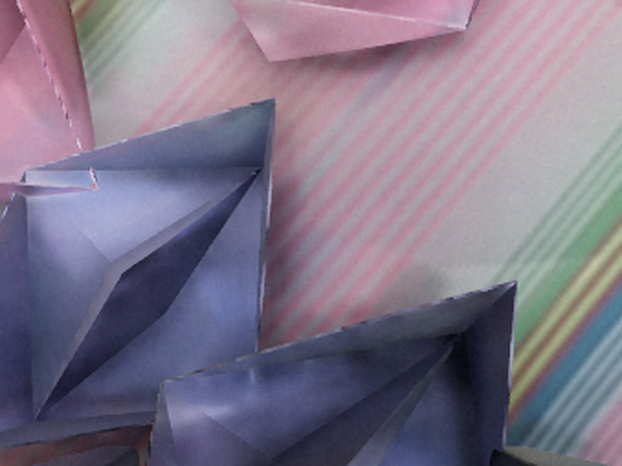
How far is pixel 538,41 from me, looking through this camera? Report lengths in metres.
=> 0.136
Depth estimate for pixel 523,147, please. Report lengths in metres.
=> 0.133
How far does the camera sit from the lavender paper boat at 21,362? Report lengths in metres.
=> 0.116
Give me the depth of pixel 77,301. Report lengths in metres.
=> 0.120
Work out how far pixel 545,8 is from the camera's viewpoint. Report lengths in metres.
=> 0.137
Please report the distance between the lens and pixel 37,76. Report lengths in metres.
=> 0.128
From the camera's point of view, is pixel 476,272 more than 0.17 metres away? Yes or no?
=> No
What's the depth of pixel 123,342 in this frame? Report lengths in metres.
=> 0.118
